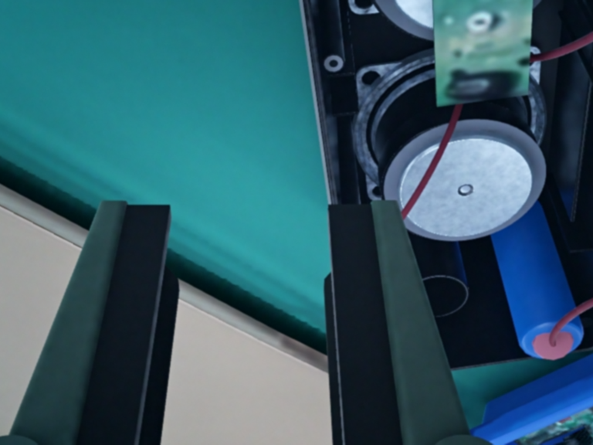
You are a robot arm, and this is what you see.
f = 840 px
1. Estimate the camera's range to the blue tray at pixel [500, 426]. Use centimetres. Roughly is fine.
Depth: 41 centimetres.
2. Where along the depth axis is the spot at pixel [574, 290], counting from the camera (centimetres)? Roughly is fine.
About 31 centimetres from the camera.
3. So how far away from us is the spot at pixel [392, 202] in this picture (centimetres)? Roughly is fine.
Somewhere near 14 centimetres.
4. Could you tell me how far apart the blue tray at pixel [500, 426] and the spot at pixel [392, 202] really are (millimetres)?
Close to 296 millimetres.
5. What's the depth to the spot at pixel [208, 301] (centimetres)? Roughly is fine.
Looks like 37 centimetres.
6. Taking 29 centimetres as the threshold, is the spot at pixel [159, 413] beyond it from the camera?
No
